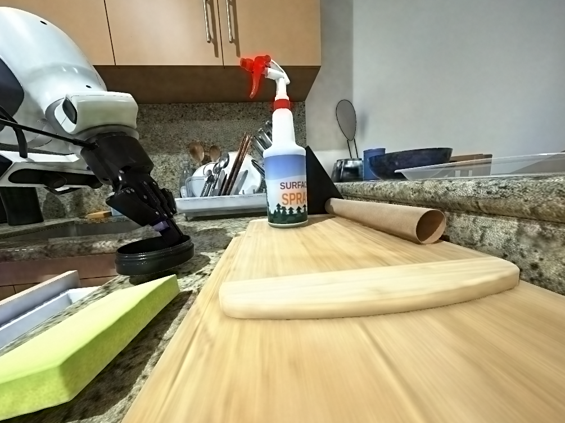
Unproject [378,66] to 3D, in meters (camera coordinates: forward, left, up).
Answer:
(1.064, -0.568, 0.861)

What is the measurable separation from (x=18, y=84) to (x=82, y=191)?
1.09 m

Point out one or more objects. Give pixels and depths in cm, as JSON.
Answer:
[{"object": "spray bottle", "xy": [279, 188], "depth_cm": 34.0}, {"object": "wooden cutting board", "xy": [317, 254], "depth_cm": 22.1}, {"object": "dish rack", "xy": [240, 204], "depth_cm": 67.1}, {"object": "clear plastic container", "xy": [557, 163], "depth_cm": 19.2}, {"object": "yellow sponge", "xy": [58, 379], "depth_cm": 9.0}]

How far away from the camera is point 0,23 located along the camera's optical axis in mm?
218

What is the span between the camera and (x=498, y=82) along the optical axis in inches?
45.09

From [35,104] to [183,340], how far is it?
1.187ft

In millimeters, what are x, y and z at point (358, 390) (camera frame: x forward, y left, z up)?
(90, -38, -89)

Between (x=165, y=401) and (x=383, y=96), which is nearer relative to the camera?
(x=165, y=401)

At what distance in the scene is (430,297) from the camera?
141mm

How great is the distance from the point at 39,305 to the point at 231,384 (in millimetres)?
479

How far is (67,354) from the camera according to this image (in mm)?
95

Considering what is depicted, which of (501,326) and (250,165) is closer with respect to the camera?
(501,326)

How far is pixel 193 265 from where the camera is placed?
0.946ft

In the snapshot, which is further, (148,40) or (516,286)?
(148,40)

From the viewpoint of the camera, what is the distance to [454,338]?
0.12m

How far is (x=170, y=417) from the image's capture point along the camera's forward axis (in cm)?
8.4

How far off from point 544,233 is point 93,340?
0.36m

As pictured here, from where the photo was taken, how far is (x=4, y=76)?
21.9cm
